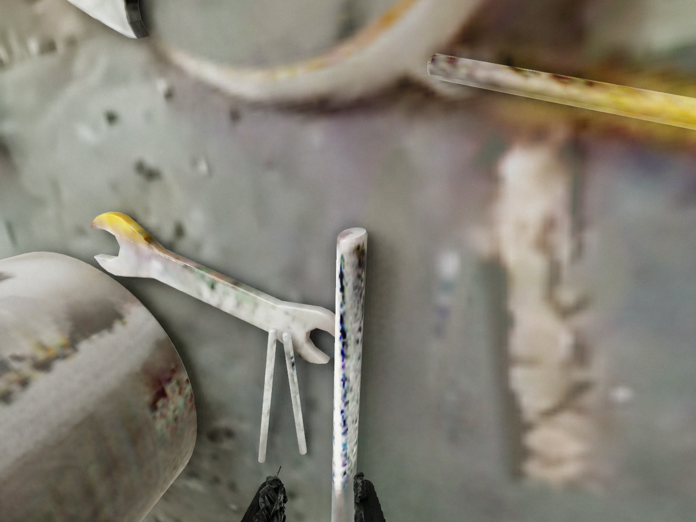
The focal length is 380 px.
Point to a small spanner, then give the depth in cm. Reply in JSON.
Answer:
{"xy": [163, 262], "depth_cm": 12.1}

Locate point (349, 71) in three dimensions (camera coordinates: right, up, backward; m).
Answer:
(0.000, 0.045, -0.090)

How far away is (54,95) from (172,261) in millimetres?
64

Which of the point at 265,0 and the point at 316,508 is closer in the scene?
the point at 265,0

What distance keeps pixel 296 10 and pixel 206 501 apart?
0.182m

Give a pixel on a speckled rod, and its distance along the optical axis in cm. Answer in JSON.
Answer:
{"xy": [352, 301], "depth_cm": 9.6}

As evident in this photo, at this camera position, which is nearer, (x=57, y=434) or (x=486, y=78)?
(x=486, y=78)

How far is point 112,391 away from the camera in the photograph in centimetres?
10.9

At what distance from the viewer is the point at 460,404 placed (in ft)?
0.355

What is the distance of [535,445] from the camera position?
0.105 metres

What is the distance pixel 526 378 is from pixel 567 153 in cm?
5.7

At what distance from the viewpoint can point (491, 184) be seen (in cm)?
8.8

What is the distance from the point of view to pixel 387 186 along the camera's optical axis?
0.313 ft

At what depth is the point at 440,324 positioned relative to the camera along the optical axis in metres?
0.102

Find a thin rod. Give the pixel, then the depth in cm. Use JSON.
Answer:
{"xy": [297, 417], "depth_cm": 12.3}

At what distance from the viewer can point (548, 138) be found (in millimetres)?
81

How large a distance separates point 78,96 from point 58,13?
0.022 meters

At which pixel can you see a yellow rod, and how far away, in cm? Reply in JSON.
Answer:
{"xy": [630, 101], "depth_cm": 6.5}

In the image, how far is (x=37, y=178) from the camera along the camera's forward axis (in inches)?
5.22

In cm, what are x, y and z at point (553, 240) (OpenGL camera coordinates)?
(4.7, 0.5, -8.7)

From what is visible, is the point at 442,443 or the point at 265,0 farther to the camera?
the point at 442,443
